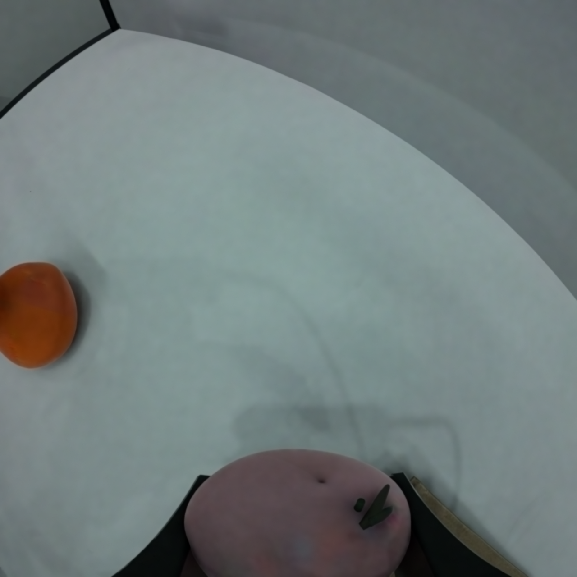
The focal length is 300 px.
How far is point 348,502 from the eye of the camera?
6.0 cm

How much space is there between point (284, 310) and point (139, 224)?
0.441 ft

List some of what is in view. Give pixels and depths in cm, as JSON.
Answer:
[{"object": "orange mandarin fruit", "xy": [32, 322], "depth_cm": 14.1}]

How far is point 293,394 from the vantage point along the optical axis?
169mm

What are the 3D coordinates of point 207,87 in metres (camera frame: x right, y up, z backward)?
(-0.090, 0.222, -0.266)

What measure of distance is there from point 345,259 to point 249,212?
0.077 meters

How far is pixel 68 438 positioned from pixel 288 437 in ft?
0.542

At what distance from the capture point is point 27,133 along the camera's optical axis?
27.6cm

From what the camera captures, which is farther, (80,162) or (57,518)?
(80,162)

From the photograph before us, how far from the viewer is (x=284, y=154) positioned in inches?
8.94

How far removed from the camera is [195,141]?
0.236m

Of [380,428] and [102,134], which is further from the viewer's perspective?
[102,134]

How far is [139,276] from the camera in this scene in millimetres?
195

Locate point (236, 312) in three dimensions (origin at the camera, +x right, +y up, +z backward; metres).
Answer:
(-0.033, -0.015, -0.186)

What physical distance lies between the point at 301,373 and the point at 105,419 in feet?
0.460

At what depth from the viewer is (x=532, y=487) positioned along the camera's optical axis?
135mm

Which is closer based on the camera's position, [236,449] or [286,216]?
[236,449]

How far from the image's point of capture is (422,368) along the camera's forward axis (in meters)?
0.172
